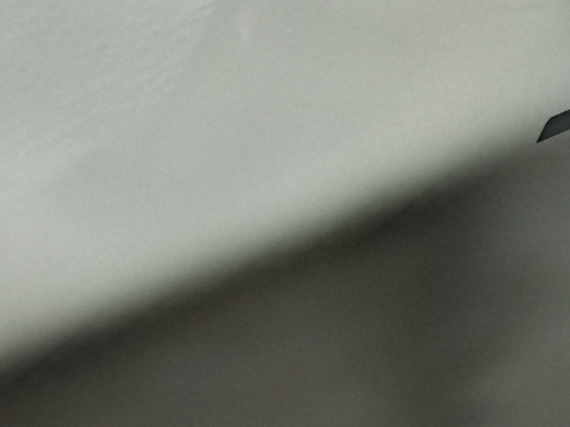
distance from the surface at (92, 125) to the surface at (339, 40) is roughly 0.6 feet
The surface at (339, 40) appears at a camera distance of 5.0 feet.
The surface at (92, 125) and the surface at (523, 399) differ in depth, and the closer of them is the surface at (92, 125).
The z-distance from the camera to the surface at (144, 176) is 5.1 feet.
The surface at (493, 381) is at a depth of 6.6 feet.
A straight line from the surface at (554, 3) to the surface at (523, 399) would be 1.9 feet long.
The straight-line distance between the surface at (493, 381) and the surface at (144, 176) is 1.9 feet.
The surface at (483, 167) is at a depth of 5.7 feet.
